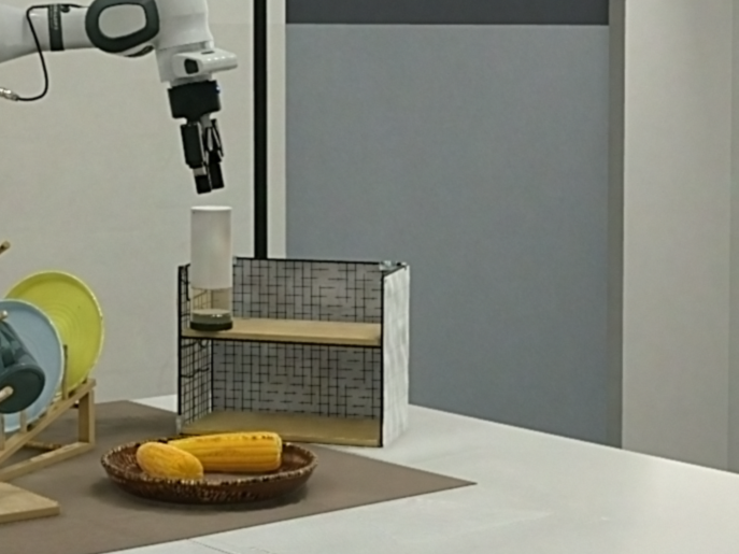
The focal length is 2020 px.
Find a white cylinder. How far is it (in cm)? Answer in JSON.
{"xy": [214, 308], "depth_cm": 295.1}
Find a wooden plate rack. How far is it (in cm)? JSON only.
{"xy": [83, 444], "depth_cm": 286.5}
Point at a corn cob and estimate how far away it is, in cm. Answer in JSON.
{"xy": [263, 452], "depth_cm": 265.2}
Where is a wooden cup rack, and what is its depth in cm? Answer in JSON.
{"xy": [12, 502], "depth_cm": 248.9}
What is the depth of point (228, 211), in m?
2.955
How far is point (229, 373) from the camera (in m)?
3.127
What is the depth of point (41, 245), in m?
3.944
